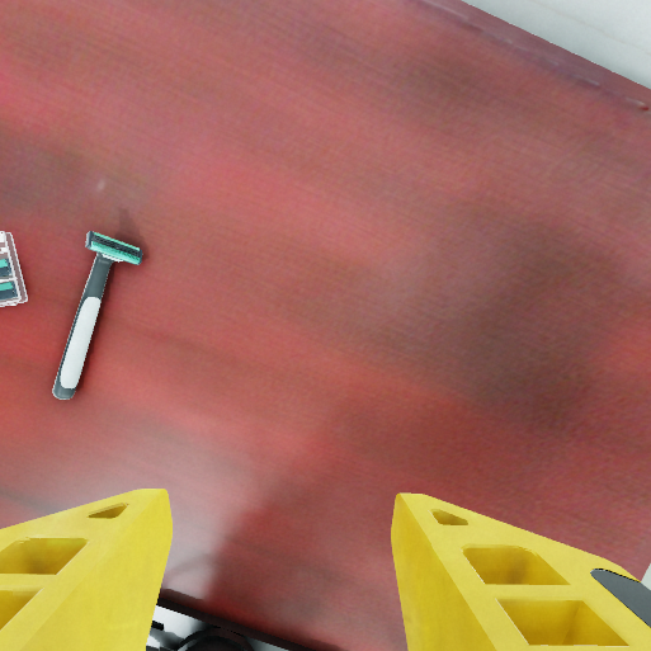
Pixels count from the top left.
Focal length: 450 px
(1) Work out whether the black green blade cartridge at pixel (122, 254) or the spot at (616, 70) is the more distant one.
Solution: spot at (616, 70)
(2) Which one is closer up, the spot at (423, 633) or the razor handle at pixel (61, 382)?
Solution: spot at (423, 633)
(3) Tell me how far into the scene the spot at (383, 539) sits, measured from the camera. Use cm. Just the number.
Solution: 35.0
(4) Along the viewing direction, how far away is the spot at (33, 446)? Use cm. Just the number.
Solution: 32.9
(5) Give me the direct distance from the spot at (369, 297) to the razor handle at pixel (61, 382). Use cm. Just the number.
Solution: 23.2
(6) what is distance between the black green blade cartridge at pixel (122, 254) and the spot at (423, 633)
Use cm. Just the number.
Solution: 30.5
